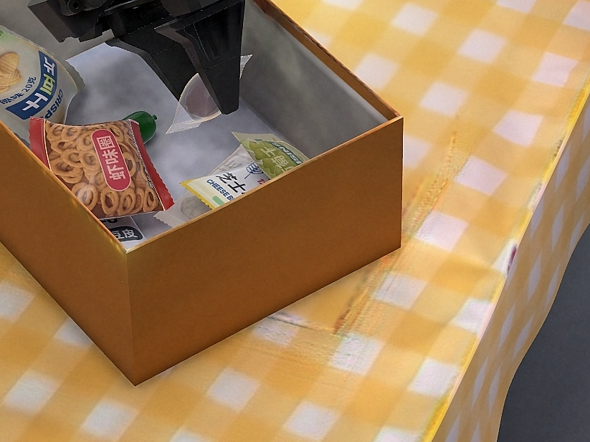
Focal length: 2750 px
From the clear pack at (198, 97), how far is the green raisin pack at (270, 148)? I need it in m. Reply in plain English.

~0.06 meters

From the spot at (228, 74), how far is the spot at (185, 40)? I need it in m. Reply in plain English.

~0.04 meters

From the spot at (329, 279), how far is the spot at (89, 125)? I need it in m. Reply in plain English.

~0.18 meters

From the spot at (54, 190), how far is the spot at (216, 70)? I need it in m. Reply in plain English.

~0.15 meters

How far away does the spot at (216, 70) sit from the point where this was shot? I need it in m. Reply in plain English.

1.74 meters.

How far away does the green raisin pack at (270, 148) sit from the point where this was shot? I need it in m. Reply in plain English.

About 1.75 meters from the camera.

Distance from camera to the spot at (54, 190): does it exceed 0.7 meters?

yes

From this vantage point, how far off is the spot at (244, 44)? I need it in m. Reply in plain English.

Approximately 1.83 meters.

